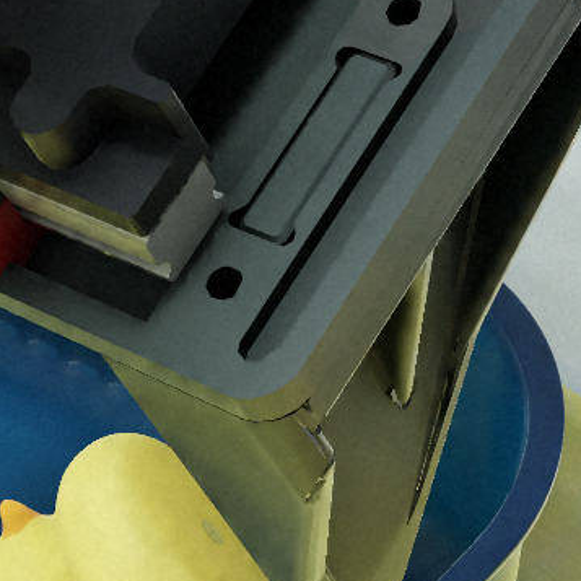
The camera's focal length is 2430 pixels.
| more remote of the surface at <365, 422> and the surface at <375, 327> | The surface at <365, 422> |
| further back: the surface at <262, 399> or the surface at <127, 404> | The surface at <127, 404> |
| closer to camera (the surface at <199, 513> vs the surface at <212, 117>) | The surface at <212, 117> |
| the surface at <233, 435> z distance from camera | 21 cm |
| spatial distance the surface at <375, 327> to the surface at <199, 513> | 18 cm |
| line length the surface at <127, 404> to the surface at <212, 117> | 23 cm |
